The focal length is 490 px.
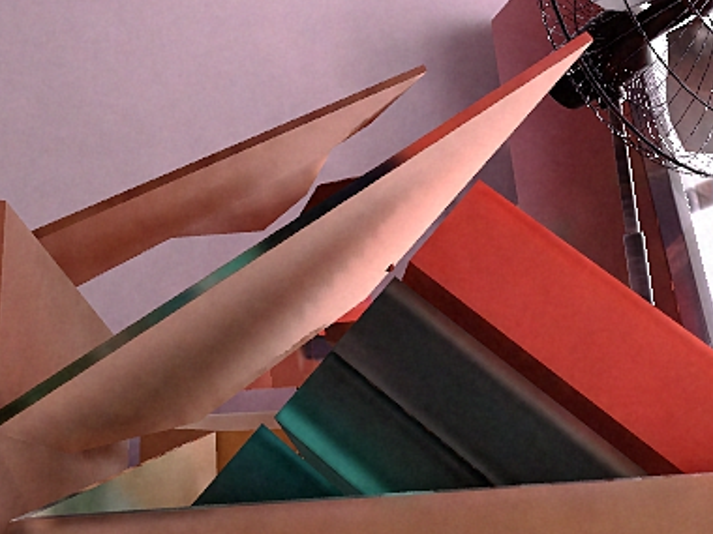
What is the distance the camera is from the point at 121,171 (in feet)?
4.552

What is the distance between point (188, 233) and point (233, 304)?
71.9cm

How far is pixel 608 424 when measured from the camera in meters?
0.231

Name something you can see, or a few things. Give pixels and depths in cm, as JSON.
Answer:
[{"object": "dark grey slab", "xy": [507, 405], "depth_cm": 22.1}]

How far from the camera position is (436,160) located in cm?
23.3

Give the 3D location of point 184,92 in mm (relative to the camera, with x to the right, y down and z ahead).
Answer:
(-548, -542, 1530)

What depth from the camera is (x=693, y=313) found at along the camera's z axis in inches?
52.49

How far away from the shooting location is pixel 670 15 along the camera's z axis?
1.005 m

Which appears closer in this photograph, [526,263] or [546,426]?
[546,426]

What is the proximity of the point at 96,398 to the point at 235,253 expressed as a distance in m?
1.279

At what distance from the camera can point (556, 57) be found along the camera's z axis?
22.6 centimetres

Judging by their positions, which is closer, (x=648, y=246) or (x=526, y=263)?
(x=526, y=263)

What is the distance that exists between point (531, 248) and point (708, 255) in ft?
4.631

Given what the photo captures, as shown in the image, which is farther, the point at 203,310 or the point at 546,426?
the point at 546,426

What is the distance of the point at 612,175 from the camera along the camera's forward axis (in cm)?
157.0

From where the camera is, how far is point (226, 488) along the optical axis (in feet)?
0.622

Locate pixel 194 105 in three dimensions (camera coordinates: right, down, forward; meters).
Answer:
(-0.518, -0.501, 1.530)

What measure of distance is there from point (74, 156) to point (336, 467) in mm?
1454
